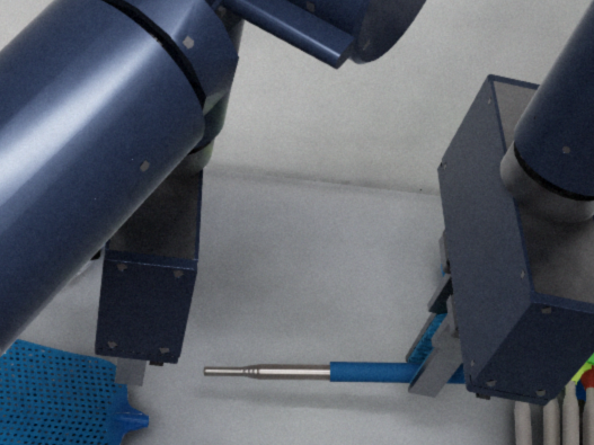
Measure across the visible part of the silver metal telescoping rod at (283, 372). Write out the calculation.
Actual size ≈ 7.8 cm
Opposite edges: (202, 372), (330, 372)
Size in pixels = 330 - 202 = 128 px
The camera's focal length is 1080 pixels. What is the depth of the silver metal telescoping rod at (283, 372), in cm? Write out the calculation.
Distance from the camera = focal length × actual size / size in pixels = 1080 × 7.8 / 128 = 65.8 cm
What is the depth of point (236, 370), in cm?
66.9
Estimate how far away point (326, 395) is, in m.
0.72
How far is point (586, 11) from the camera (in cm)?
46.8
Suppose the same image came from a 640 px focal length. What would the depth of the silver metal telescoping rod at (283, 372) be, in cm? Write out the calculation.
Distance from the camera = focal length × actual size / size in pixels = 640 × 7.8 / 128 = 39.0 cm
